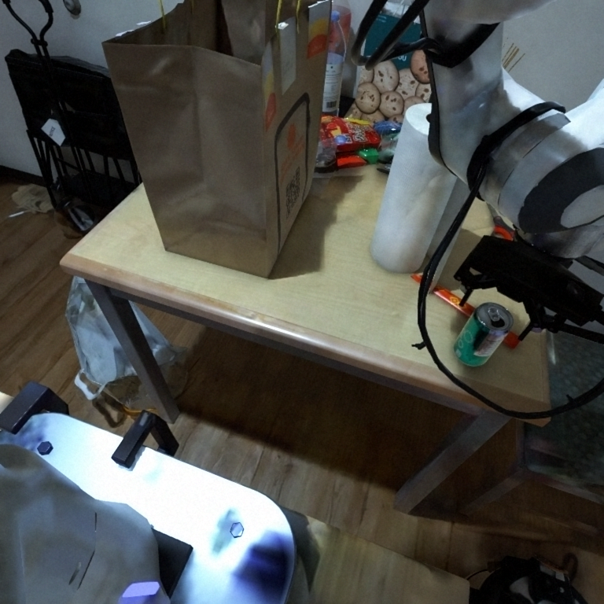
Operator: Less than 1.5 metres from the camera: is that where the wooden chair located at column 510, row 477 is?
Robot: yes
Operator: distance from camera to the beverage can located at column 491, row 329?
Robot: about 0.585 metres
Operator: How far is the beverage can located at column 491, row 329 from the folded cart located at column 49, row 88?
Robot: about 1.531 metres
Operator: Distance between the wooden chair located at column 510, row 477 and the paper bag located at column 239, row 158 please
Robot: about 0.933 metres
